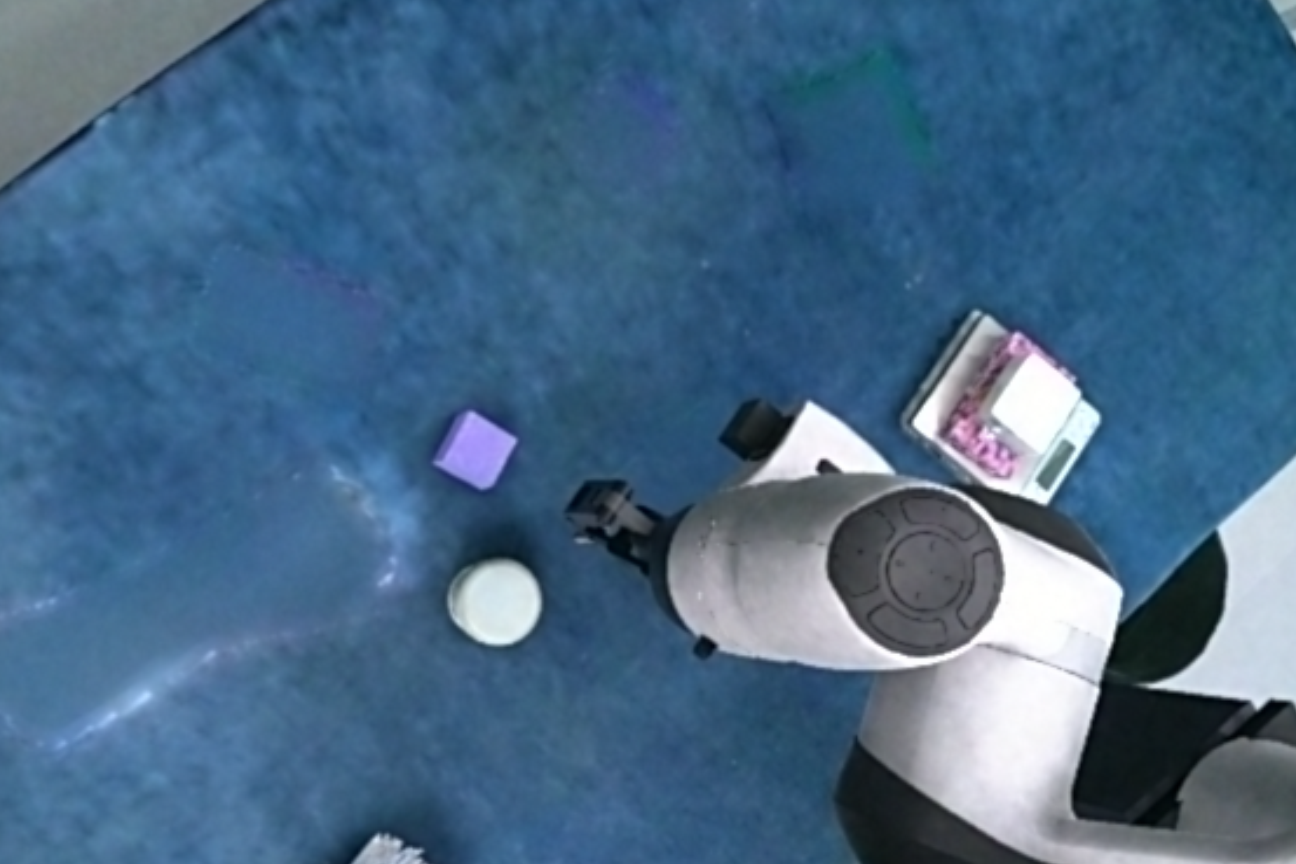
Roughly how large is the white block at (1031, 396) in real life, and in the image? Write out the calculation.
Physical size ≈ 5.9 cm
Edges: (1003, 442), (1050, 367)
Size in the image = √((1050 - 1003)² + (442 - 367)²) = 89 px
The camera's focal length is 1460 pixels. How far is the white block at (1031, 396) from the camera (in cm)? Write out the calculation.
Distance from the camera = focal length × physical size / size in the image = 1460 × 5.9 / 89 = 96.8 cm
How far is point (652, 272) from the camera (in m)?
1.01
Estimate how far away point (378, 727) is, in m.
0.96
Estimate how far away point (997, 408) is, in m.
1.00
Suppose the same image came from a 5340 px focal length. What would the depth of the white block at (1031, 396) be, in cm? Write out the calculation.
Distance from the camera = focal length × physical size / size in the image = 5340 × 5.9 / 89 = 354.0 cm
